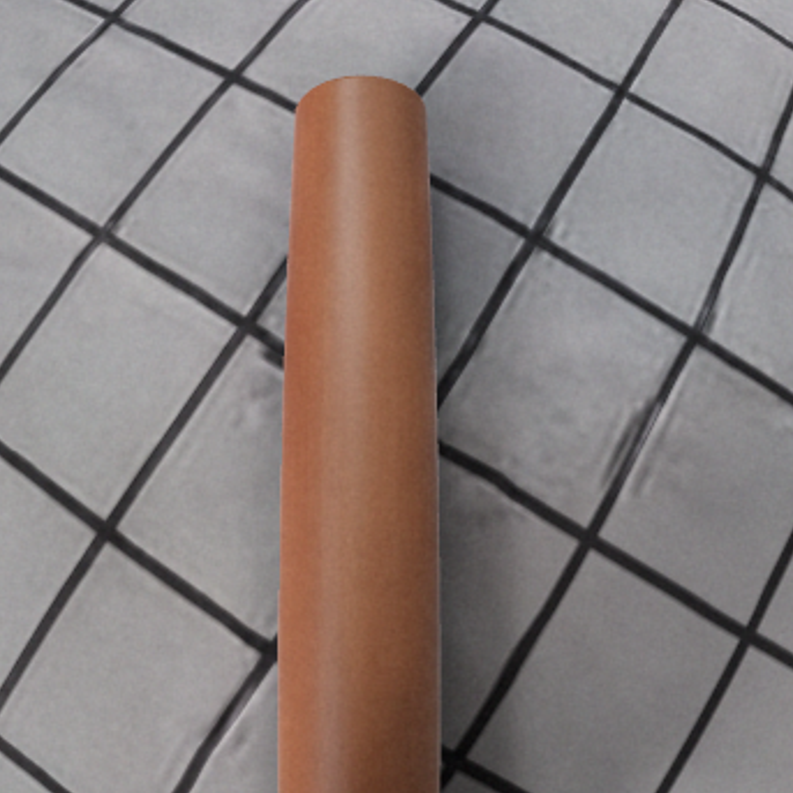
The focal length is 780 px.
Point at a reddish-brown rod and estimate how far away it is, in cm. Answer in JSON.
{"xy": [373, 553], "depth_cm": 11.2}
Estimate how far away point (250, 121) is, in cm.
16.3
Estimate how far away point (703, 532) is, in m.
0.14
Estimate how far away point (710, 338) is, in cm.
15.0
